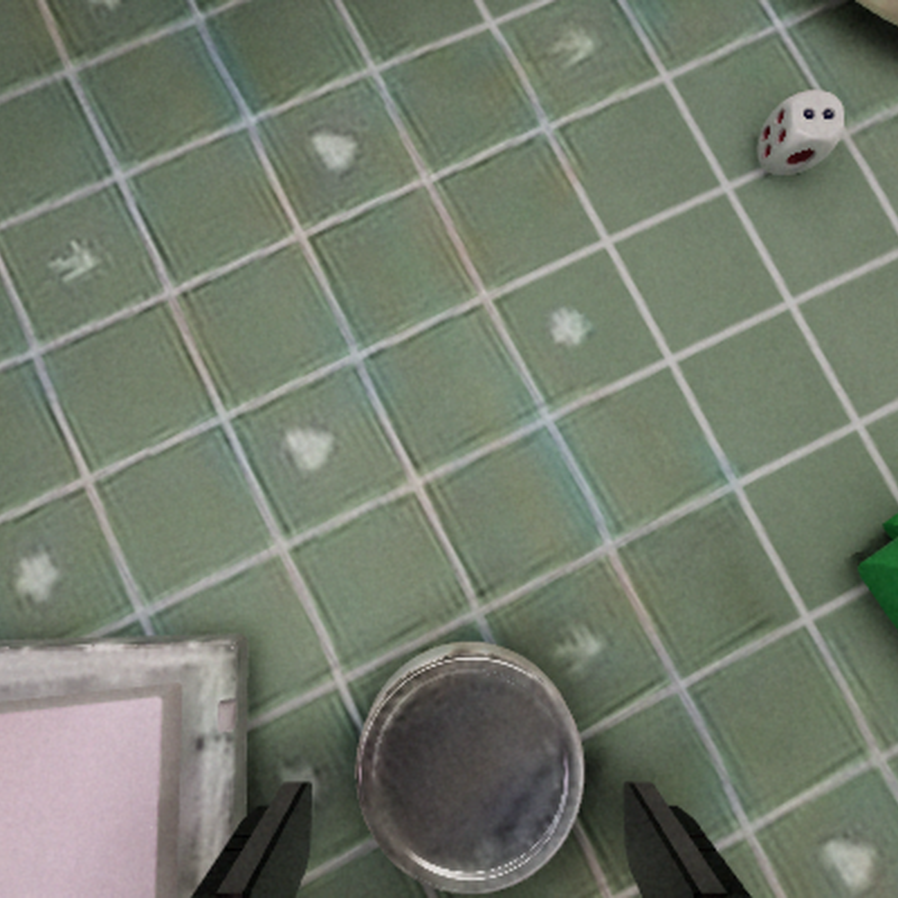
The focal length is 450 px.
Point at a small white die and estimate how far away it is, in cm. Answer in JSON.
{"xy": [780, 149], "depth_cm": 15.2}
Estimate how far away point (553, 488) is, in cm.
15.2
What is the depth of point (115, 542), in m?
0.149
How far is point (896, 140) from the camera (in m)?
0.165
